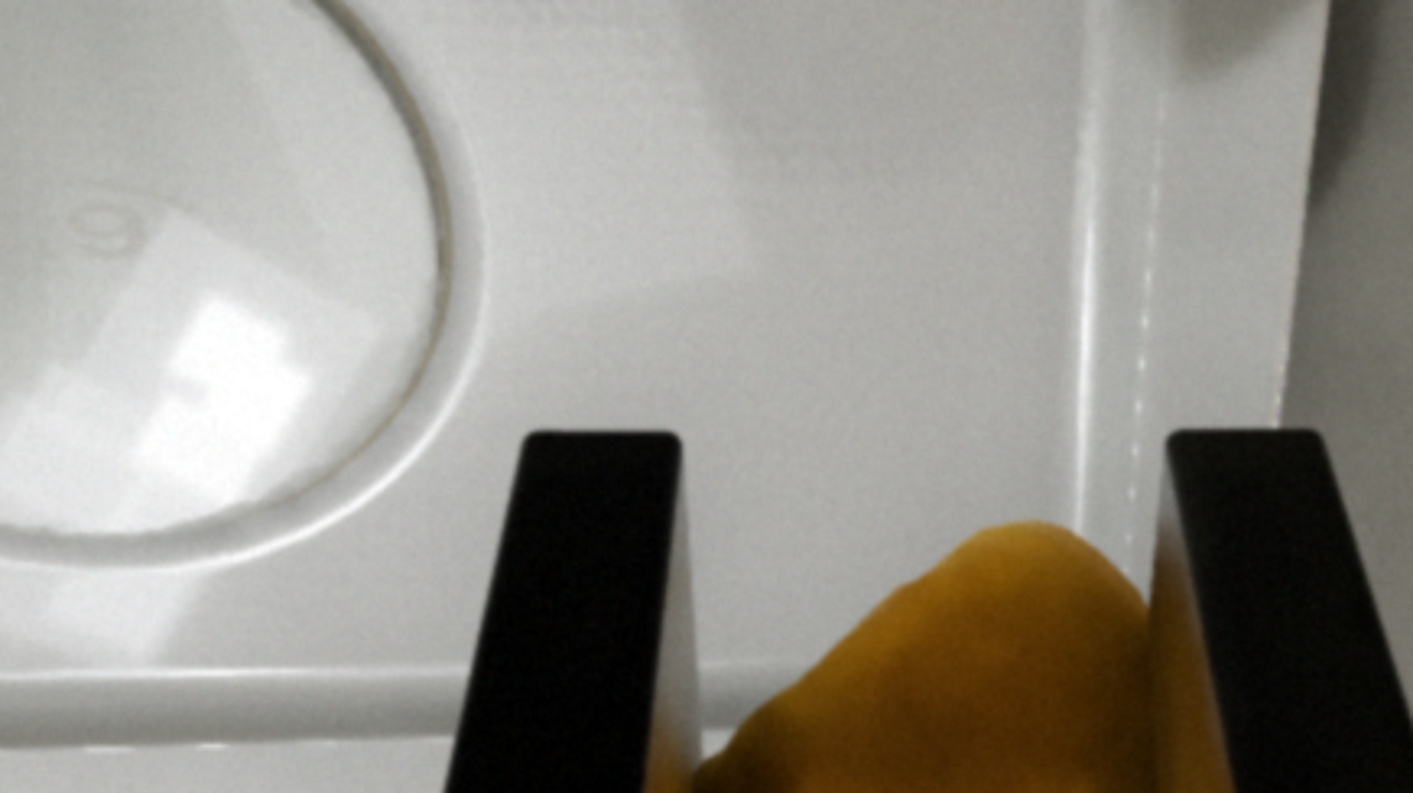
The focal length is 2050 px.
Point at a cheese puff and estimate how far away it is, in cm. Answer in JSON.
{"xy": [995, 762], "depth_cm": 8.6}
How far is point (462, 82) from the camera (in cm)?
12.5
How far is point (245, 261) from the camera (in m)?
0.130
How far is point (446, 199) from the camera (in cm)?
13.0
